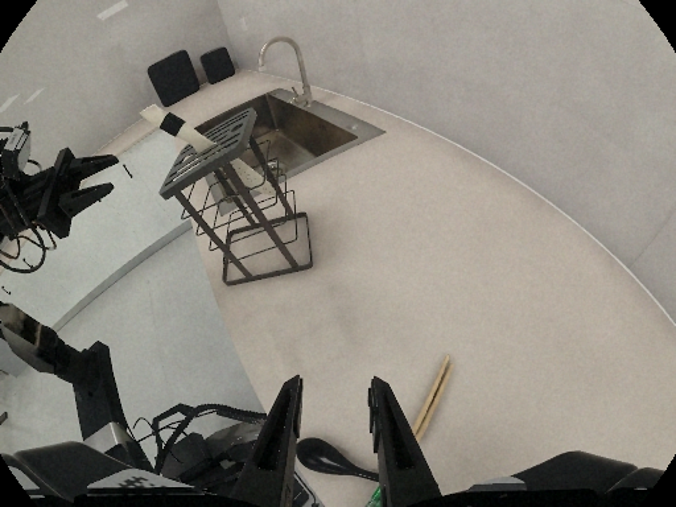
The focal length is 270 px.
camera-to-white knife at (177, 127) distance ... 242 mm.
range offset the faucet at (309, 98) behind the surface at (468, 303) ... 460 mm.
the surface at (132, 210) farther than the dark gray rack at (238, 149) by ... 1135 mm.
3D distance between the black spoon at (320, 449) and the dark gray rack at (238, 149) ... 319 mm.
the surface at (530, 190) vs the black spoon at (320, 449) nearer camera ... The black spoon at (320, 449).
